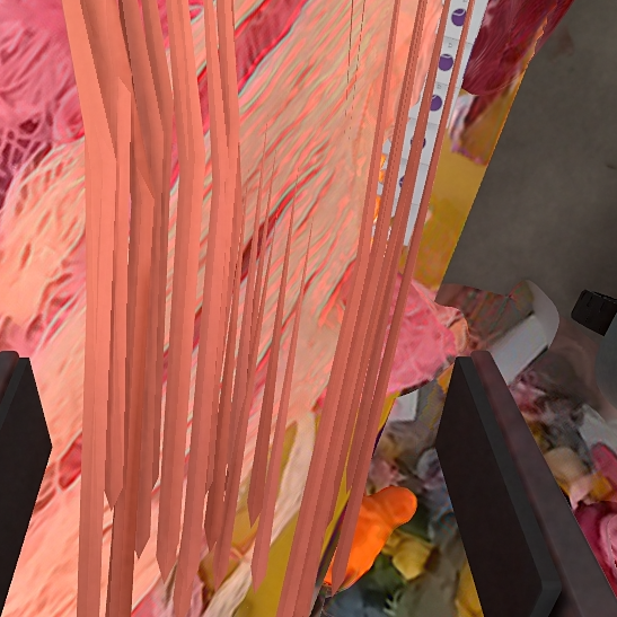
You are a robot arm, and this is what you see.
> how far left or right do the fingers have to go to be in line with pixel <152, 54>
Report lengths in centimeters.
left 2.3 centimeters
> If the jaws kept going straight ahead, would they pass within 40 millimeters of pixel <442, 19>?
no
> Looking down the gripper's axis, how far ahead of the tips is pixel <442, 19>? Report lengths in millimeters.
~55 millimeters
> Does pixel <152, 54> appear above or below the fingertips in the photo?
above
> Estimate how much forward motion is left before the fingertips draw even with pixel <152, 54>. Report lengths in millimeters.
~64 millimeters
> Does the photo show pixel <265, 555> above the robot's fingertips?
no
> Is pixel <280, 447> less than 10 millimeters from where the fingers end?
no
